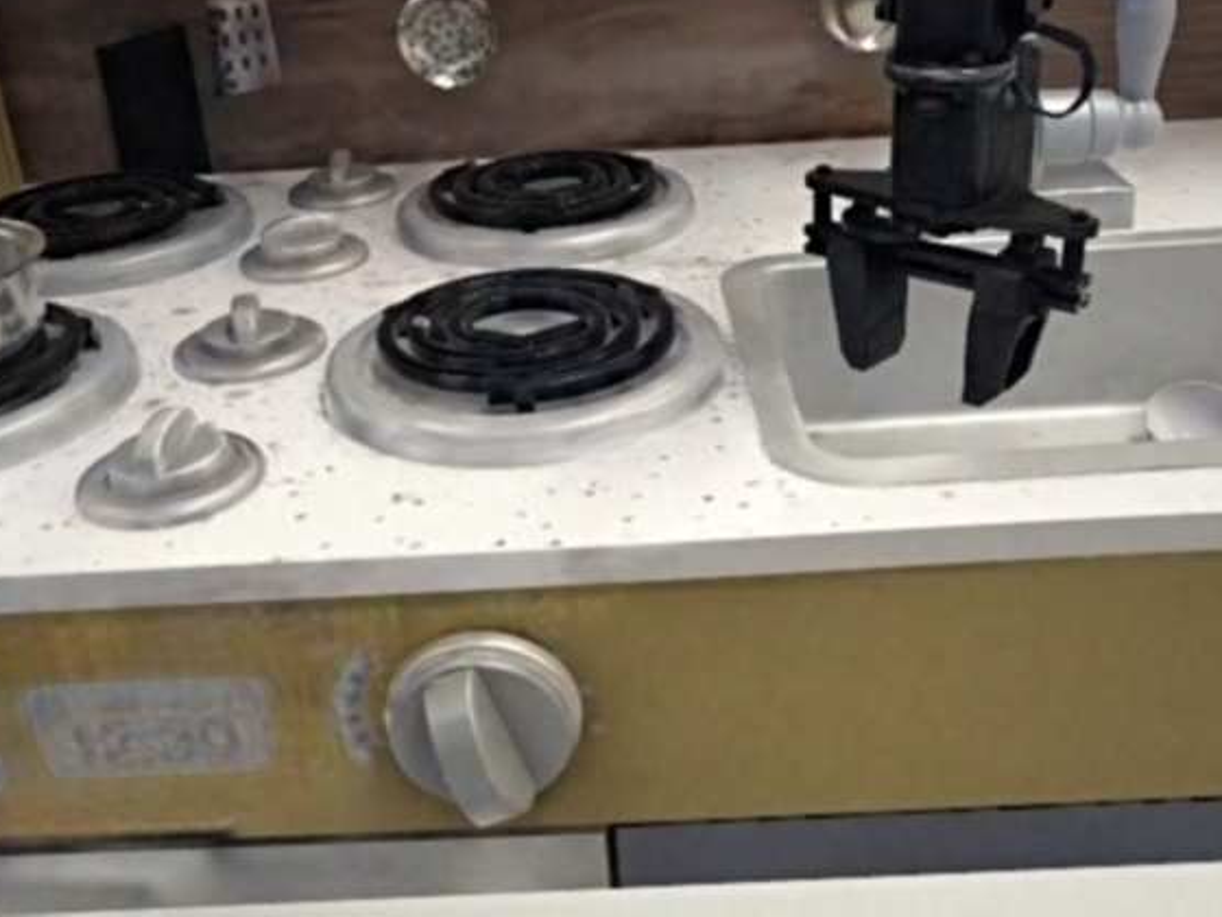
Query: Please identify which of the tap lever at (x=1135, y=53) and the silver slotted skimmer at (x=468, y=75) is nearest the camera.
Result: The tap lever
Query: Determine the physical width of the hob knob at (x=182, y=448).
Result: 3.4 cm
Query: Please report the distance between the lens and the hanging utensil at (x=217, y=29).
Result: 61.7 cm
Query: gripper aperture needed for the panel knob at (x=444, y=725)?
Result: 5.0 cm
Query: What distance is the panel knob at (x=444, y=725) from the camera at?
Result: 34.7 cm
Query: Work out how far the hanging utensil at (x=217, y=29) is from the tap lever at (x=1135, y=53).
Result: 40.3 cm
